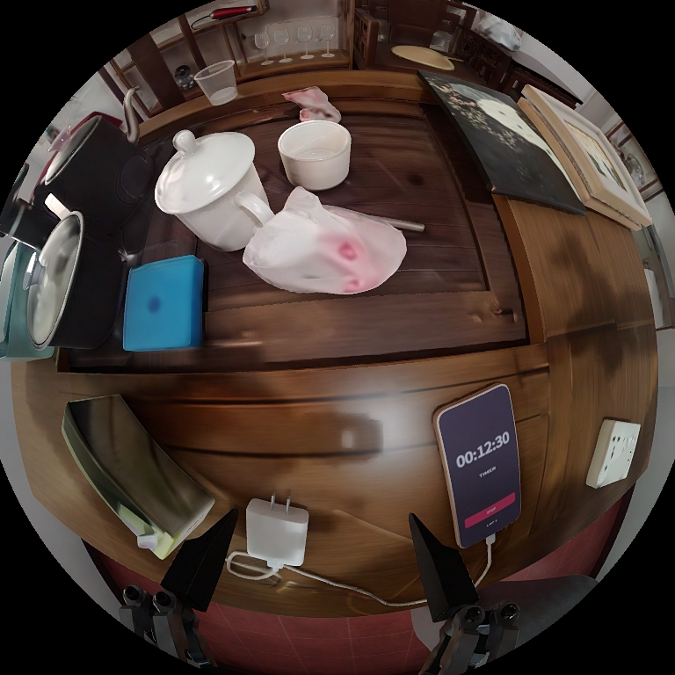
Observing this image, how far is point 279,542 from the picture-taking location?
0.147 meters

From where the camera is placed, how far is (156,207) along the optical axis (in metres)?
0.243

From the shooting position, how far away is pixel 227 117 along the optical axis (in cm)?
26.3

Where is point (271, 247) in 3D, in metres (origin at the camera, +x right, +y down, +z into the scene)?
(-0.045, -0.060, 0.154)

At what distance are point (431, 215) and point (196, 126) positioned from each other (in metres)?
0.416

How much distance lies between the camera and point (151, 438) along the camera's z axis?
178 millimetres

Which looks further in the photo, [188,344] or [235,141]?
[188,344]

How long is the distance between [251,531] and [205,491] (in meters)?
0.059

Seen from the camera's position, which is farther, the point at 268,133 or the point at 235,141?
the point at 268,133

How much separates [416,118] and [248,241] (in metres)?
0.324

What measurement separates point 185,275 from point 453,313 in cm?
25.9

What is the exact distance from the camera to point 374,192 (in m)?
0.246

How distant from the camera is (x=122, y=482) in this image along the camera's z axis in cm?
11.1

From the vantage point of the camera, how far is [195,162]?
128 mm

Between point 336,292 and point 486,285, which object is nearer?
point 336,292

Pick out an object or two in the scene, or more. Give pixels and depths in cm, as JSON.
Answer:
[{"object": "smartphone", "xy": [475, 471], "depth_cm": 16.6}, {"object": "small blue box", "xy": [153, 308], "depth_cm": 19.3}, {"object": "white pink plastic bag", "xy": [318, 235], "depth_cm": 14.9}, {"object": "tissue box", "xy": [145, 489], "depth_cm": 12.3}, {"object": "black rectangular panel", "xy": [504, 166], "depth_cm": 19.1}, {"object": "black pot", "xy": [105, 272], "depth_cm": 18.0}]

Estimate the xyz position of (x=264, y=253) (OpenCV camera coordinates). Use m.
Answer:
(-0.050, -0.058, 0.158)

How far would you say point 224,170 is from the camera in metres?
0.138
